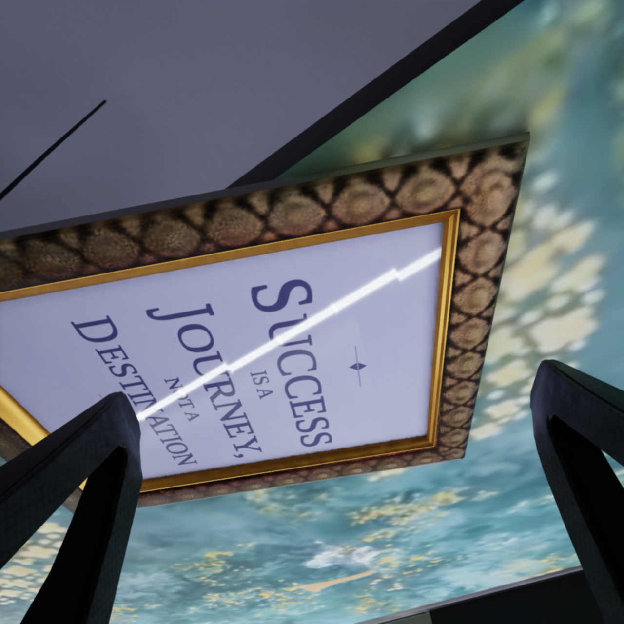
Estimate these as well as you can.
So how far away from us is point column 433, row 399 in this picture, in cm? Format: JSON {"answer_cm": 20.6}
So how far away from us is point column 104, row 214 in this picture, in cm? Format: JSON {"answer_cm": 13.2}
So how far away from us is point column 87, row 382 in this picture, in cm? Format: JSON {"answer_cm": 18.3}
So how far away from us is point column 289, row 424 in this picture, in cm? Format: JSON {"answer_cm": 21.6}
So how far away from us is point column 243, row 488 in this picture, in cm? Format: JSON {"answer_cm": 24.4}
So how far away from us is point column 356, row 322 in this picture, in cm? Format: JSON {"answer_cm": 17.1}
